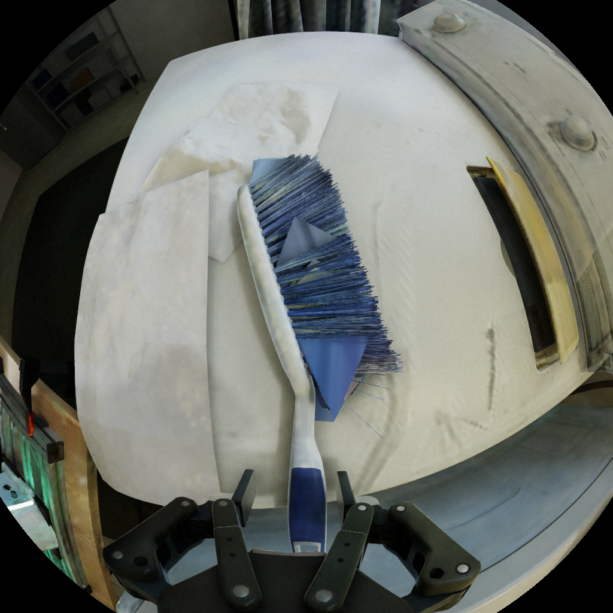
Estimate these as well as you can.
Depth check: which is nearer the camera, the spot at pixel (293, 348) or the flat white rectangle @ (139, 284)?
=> spot at pixel (293, 348)
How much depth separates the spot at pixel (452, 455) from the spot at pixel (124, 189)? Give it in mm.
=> 57
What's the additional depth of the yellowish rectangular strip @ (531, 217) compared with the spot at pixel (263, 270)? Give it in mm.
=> 24
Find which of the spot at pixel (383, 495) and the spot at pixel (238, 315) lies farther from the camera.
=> spot at pixel (383, 495)
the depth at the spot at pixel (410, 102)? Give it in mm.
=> 232
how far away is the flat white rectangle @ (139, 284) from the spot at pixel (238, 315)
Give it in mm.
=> 89
